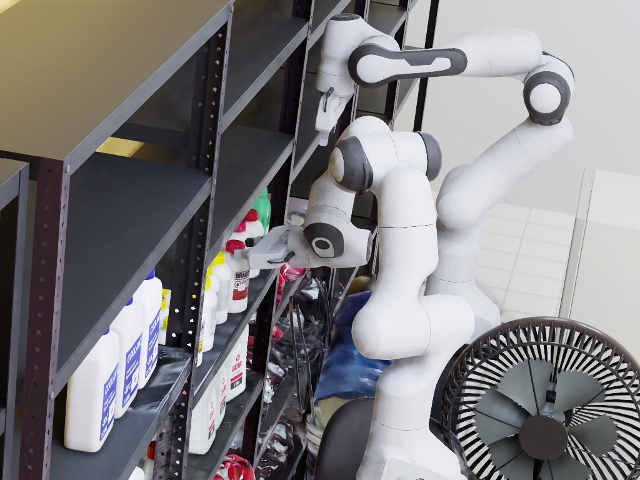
The camera's distance to the floor fan located at <527, 449> comes out to 13.4 ft.
Along the optical axis, point <304, 99> is offset behind point <187, 64> by 4.1 ft.
The z-distance from the camera to point <274, 123> is 15.6 ft.
The vector from the floor fan located at <527, 449> to point <274, 123> has a length of 3.9 ft.
Measured from the camera, the farther of point <426, 230> and point <582, 275> is point <582, 275>.
The direct distance between point <500, 453> and point <304, 99> works out to 4.2 ft.
